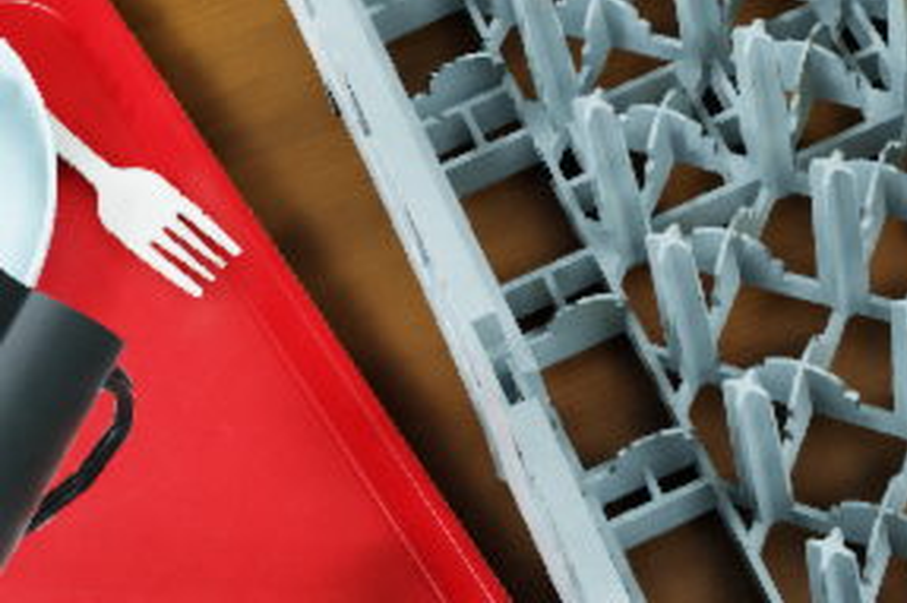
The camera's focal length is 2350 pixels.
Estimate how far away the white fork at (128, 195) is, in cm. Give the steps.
Real span ~ 2.3 cm
Opposite edges: (104, 225), (149, 171)
Span in the image = sqrt((149 - 104)**2 + (225 - 171)**2) = 70 px
Distance from the camera = focal length * real span / span in the image = 2350 * 2.3 / 70 = 77.2 cm
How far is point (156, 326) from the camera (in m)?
0.769
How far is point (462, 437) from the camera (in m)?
0.744
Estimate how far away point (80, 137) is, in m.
0.811
